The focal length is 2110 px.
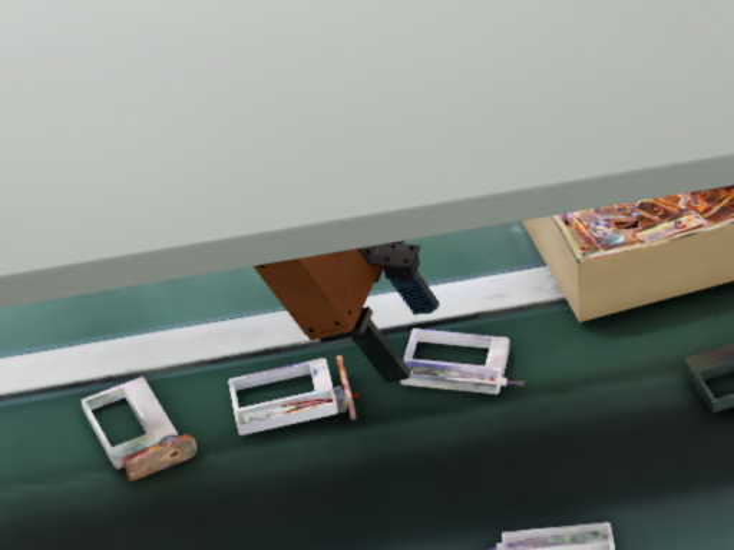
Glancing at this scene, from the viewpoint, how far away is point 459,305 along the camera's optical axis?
1.871 metres

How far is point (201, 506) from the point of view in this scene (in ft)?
5.659

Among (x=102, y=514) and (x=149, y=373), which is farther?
(x=149, y=373)

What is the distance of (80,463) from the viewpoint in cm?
177.2

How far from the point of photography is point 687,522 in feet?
5.487

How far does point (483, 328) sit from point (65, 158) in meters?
0.641

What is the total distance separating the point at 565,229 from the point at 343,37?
50.1 cm

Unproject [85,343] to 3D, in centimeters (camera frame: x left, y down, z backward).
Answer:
(25.0, 6.1, -187.2)

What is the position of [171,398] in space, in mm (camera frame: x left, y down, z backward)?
(169, 107, -1821)

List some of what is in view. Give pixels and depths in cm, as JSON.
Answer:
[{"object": "brown strip", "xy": [187, 449], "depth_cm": 175.6}]

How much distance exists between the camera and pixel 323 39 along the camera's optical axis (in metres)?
1.371

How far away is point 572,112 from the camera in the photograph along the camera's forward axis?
50.91 inches

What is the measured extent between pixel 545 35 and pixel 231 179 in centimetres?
23.6

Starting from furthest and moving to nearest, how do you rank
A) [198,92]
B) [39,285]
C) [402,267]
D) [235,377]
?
[235,377], [402,267], [198,92], [39,285]

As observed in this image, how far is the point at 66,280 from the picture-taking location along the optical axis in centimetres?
122.9

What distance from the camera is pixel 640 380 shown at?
1.795 m

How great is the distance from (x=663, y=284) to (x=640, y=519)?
0.826 feet

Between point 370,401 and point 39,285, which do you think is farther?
point 370,401
